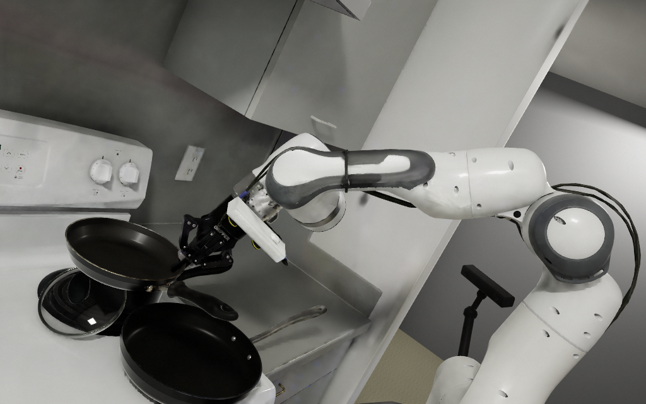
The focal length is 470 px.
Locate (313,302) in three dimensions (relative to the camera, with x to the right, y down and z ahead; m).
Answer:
(-0.029, 0.312, 1.465)

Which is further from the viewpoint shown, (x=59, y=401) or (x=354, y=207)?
(x=354, y=207)

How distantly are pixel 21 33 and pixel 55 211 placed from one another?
1.184 feet

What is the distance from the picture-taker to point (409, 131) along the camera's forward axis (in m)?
1.509

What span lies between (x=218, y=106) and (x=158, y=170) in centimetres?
25.7

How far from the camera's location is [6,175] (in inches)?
34.31

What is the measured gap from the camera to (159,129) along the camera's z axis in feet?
4.143

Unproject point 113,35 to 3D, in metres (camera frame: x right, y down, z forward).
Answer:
(-0.457, -0.364, 1.024)

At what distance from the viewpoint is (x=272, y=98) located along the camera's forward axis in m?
1.061

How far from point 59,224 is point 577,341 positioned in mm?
1003

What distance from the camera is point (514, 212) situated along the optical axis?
2.335 ft

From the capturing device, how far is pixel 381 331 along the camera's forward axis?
5.013ft

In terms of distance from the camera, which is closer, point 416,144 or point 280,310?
point 280,310

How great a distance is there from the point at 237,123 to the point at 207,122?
5.21 inches

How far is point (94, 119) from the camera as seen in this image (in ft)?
3.584

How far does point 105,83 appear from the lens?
1.066 metres

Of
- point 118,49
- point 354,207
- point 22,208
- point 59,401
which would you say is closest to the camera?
point 59,401
